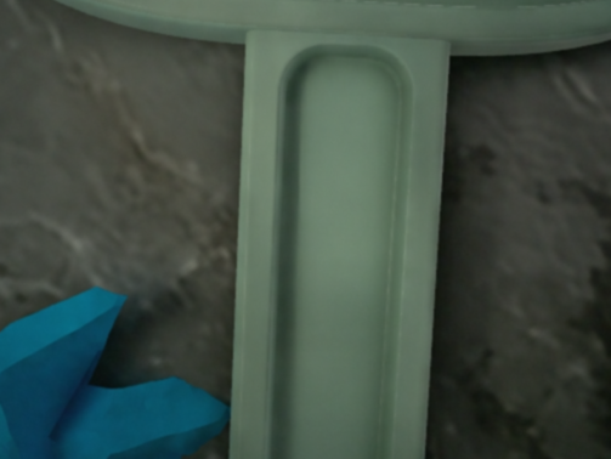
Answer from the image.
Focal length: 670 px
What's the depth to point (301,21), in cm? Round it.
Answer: 7
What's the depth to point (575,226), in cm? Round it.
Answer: 8
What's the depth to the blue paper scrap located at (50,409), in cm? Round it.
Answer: 8
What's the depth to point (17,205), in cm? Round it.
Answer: 8
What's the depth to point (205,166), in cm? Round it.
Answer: 8
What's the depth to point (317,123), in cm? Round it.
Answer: 8
